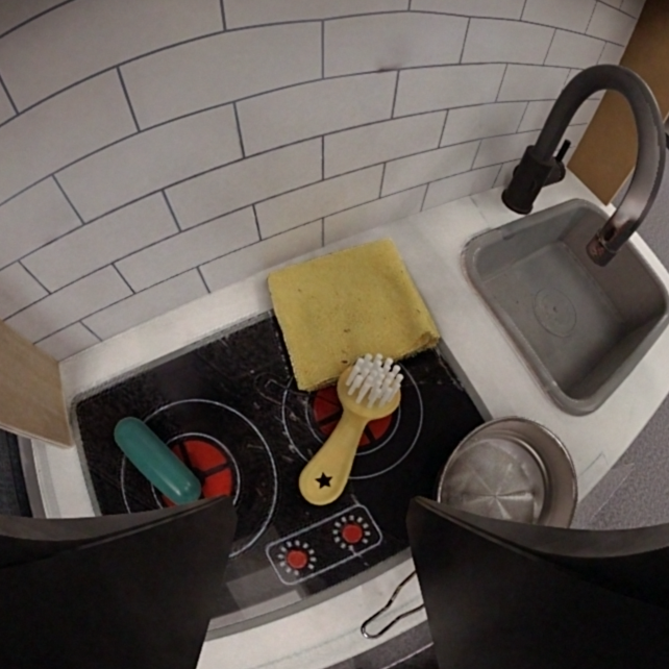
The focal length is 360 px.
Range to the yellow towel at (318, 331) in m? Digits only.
0.250

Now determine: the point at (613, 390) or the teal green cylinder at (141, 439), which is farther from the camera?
point at (613, 390)

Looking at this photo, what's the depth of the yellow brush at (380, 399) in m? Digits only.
0.218

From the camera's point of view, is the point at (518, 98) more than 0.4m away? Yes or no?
no

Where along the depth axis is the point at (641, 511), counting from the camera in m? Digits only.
0.735

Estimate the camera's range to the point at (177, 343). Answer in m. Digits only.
0.251

